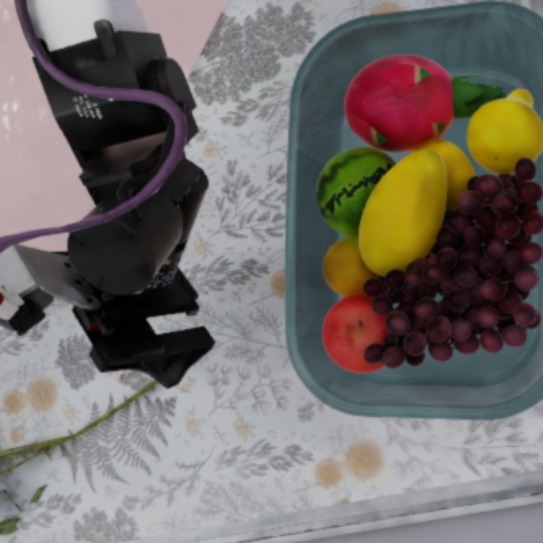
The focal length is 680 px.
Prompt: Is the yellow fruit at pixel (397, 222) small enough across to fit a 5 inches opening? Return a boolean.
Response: true

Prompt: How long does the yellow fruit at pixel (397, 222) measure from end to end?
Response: Looks like 4.6 inches.

